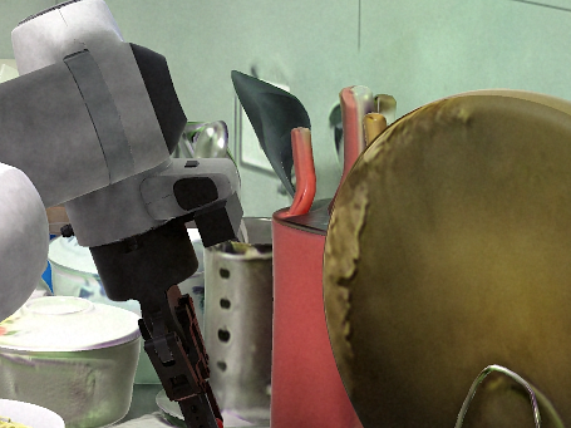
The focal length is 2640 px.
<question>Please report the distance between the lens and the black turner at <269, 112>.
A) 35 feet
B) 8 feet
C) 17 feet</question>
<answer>B</answer>
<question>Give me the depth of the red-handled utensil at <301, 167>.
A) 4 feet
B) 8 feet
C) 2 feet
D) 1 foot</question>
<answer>B</answer>
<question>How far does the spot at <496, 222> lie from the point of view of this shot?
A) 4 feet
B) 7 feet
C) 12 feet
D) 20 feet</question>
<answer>B</answer>
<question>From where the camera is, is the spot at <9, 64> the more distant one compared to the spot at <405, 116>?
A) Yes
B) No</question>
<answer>A</answer>
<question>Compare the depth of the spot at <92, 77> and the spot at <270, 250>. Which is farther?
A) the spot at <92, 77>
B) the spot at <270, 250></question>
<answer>B</answer>
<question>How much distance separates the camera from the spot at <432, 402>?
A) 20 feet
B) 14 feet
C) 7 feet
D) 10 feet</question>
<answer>C</answer>
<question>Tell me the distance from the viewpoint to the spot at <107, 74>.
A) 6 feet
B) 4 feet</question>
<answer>A</answer>
